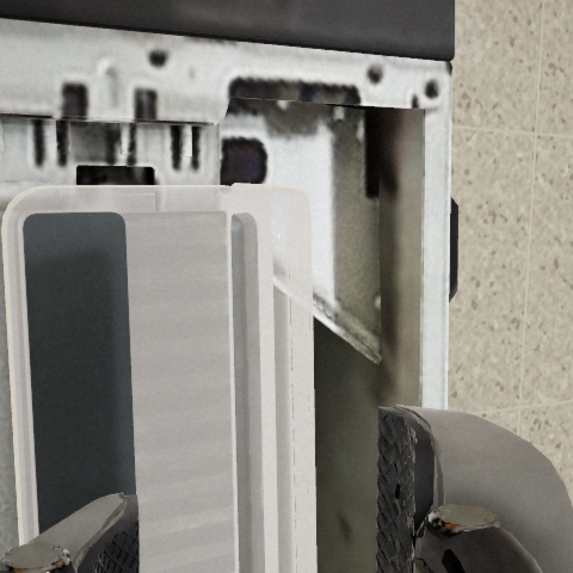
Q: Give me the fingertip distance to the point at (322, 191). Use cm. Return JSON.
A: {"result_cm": 12.2}
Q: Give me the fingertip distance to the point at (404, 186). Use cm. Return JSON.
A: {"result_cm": 13.3}
